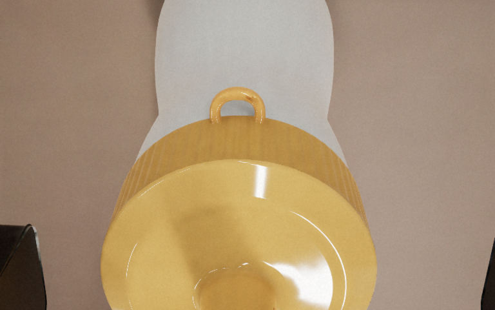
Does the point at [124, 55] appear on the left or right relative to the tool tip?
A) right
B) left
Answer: B
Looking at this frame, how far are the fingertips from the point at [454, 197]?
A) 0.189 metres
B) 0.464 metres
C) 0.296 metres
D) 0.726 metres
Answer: A
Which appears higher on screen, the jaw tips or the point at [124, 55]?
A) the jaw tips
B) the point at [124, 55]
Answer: B
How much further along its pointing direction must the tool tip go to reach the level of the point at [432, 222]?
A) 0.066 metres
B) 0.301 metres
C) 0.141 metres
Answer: C
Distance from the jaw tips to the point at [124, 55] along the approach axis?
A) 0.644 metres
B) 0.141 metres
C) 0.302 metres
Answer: B
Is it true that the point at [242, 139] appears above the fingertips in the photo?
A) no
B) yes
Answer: B
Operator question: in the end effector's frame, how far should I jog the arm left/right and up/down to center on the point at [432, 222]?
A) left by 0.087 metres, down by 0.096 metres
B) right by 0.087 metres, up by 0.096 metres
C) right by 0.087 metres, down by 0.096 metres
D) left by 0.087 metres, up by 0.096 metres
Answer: C
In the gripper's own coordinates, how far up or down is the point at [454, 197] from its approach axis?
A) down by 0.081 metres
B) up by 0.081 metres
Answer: A
